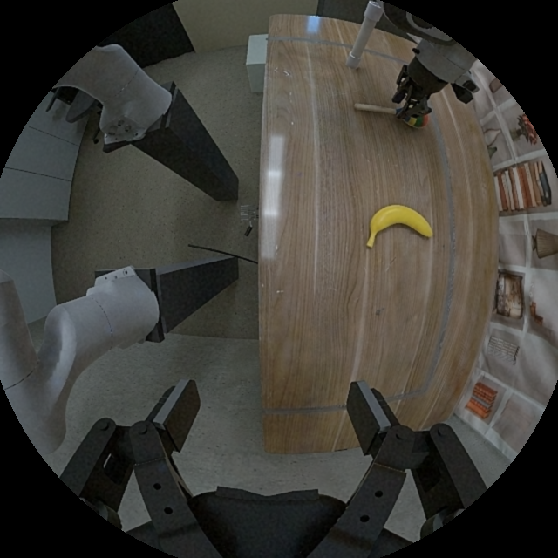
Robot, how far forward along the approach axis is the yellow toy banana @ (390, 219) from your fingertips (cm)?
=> Around 26.4 cm forward.
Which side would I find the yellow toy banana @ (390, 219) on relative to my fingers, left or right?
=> My answer: right.
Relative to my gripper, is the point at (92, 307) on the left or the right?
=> That's left.
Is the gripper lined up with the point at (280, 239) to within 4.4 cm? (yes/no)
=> No.
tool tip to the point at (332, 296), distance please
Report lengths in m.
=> 0.318 m in a straight line.
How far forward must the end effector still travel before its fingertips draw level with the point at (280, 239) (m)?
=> Around 0.299 m forward.
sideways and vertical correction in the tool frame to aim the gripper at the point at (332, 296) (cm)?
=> It's 11.1 cm right and 2.1 cm down in the gripper's frame.
